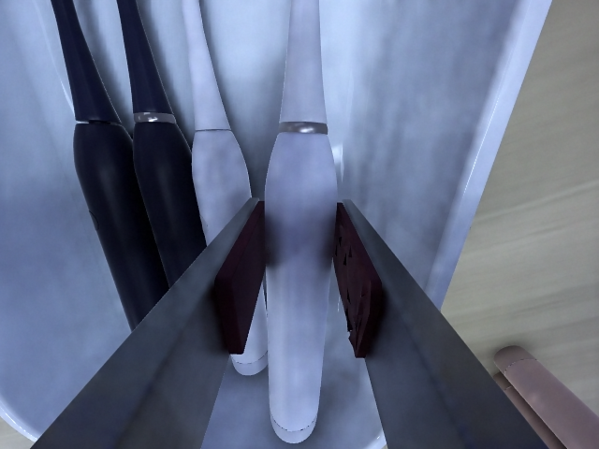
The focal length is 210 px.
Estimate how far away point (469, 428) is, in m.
0.02
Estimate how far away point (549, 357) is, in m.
0.16
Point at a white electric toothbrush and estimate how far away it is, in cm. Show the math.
Location: (310, 250)
Edges: (265, 221), (336, 221)
Size in the image = 336 − 265 = 71 px
Real size ≈ 2.2 cm
Depth = focal length × real size / size in the image = 210 × 2.2 / 71 = 6.5 cm
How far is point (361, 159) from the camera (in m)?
0.10
